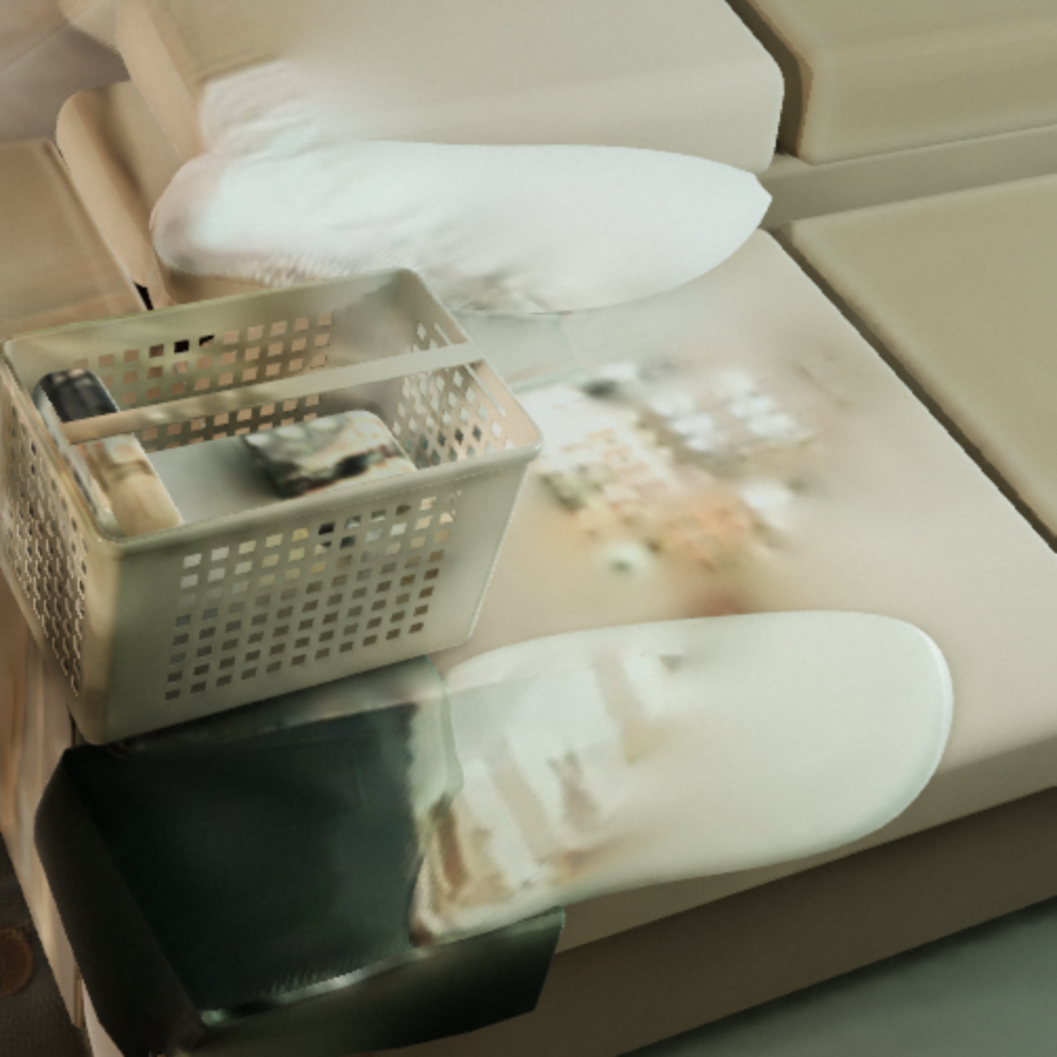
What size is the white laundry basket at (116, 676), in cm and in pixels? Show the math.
Real size ~ 52.9 cm
Edge pixels: (0, 549), (541, 451)
Size in the image = sqrt((541 - 0)**2 + (549 - 451)**2) = 550 px
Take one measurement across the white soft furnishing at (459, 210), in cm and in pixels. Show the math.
Real size ~ 20.1 cm
Edge pixels: (458, 309), (461, 144)
Size in the image = sqrt((461 - 458)**2 + (309 - 144)**2) = 165 px
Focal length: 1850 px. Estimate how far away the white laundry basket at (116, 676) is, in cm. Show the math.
Distance from the camera = focal length * real size / size in the image = 1850 * 52.9 / 550 = 177.9 cm
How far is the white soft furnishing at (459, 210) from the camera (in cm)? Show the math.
Distance from the camera = focal length * real size / size in the image = 1850 * 20.1 / 165 = 225.4 cm
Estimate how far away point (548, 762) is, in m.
1.79
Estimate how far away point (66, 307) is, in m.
2.17
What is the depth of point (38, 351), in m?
1.71
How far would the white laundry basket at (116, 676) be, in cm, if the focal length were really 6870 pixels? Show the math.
Distance from the camera = focal length * real size / size in the image = 6870 * 52.9 / 550 = 660.8 cm
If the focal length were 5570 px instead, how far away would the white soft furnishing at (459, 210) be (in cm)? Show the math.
Distance from the camera = focal length * real size / size in the image = 5570 * 20.1 / 165 = 678.5 cm
